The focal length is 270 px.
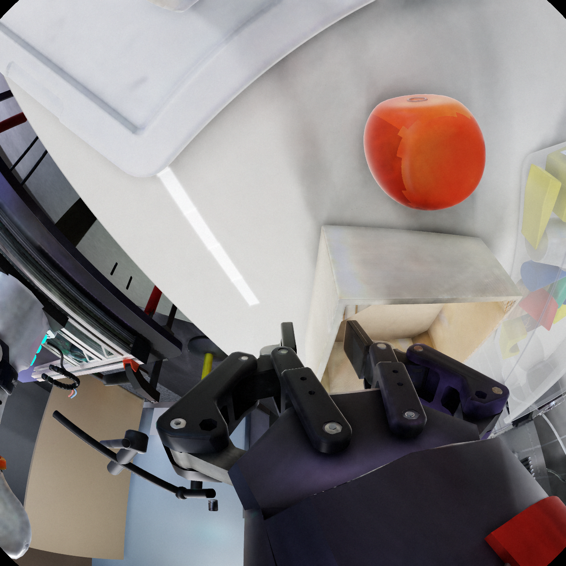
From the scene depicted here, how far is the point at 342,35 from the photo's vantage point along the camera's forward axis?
8.5 centimetres

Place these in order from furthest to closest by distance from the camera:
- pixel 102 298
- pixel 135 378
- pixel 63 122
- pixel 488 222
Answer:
pixel 135 378
pixel 102 298
pixel 488 222
pixel 63 122

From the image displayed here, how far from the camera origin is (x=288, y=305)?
220 mm

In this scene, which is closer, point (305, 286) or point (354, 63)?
point (354, 63)

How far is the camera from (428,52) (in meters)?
0.09

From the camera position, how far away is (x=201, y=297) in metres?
0.21

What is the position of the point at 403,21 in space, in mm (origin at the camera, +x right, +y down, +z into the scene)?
(59, -128, 75)

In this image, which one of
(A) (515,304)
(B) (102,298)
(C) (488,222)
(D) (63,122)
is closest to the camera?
(D) (63,122)

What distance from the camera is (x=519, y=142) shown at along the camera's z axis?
0.364 ft

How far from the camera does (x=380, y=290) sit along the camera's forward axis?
0.12m

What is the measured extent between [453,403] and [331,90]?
163mm

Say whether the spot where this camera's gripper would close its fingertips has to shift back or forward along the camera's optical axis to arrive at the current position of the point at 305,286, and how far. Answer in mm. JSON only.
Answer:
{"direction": "forward", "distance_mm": 35}

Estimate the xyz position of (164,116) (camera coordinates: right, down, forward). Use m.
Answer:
(-0.056, -0.079, 0.101)

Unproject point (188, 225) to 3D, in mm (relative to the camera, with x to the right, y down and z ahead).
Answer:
(-61, -37, 162)

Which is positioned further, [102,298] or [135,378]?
[135,378]

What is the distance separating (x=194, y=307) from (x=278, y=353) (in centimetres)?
12.5

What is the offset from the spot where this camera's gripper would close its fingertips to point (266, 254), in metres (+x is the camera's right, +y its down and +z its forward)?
(-0.033, -0.053, 0.012)

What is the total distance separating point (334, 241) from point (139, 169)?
117 millimetres

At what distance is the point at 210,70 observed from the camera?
88 millimetres

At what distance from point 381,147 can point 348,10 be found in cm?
6.7

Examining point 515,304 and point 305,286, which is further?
point 305,286

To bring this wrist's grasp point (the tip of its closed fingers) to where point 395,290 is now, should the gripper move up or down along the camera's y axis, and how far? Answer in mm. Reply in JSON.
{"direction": "up", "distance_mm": 30}

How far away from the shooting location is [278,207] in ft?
0.51

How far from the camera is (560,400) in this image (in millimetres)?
309

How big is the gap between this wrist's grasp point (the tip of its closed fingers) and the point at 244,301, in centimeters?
7.3

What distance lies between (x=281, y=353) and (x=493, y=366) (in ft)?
1.55

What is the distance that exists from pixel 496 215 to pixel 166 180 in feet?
0.76
